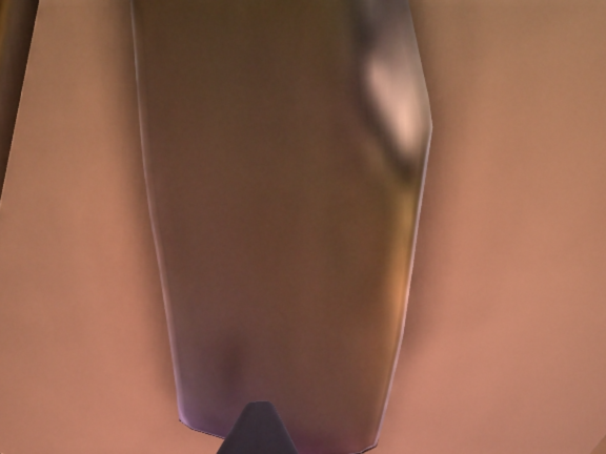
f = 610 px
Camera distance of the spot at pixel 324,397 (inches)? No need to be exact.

The distance from the camera to the spot at pixel 324,397 is 9 in.

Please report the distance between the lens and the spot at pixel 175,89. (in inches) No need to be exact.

The camera depth at the spot at pixel 175,89 is 7 in.

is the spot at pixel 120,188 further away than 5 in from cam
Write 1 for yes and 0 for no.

1

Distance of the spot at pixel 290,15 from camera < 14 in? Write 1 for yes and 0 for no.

1

